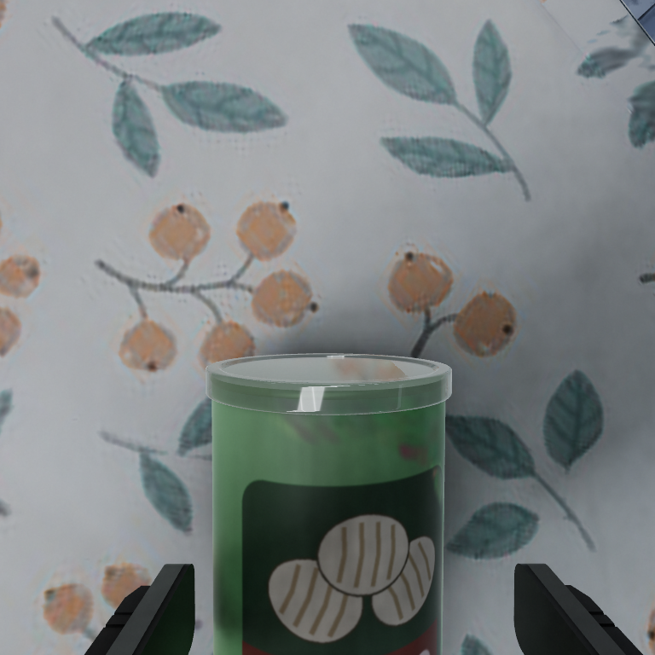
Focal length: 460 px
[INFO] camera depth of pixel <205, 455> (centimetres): 17.0
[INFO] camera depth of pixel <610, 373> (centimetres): 16.9
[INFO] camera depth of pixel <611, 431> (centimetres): 17.0
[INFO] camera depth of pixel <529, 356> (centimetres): 16.9
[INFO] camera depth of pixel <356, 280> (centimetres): 16.8
